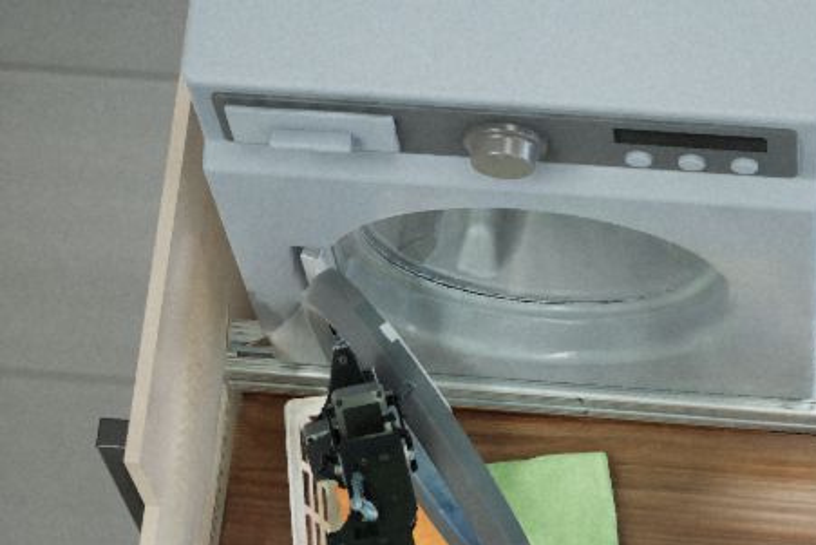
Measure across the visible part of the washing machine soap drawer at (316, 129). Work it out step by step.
Real size ~ 10.1 cm
Edge pixels: (229, 124), (397, 135)
Size in the image = sqrt((397 - 229)**2 + (135 - 124)**2) = 168 px
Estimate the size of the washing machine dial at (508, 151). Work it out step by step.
Real size ~ 4.6 cm
Edge pixels: (469, 151), (545, 151)
Size in the image = 545 - 469 = 76 px
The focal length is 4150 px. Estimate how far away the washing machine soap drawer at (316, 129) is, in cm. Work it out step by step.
Distance = focal length * real size / size in the image = 4150 * 10.1 / 168 = 249.5 cm
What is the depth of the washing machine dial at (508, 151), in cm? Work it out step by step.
Distance = focal length * real size / size in the image = 4150 * 4.6 / 76 = 251.2 cm
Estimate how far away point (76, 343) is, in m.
3.821
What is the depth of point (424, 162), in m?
2.504
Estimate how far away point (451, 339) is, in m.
2.770
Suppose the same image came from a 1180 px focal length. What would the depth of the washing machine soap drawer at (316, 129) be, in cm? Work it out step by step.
Distance = focal length * real size / size in the image = 1180 * 10.1 / 168 = 70.9 cm
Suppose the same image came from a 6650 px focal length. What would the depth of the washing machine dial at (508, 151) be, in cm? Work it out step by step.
Distance = focal length * real size / size in the image = 6650 * 4.6 / 76 = 402.5 cm
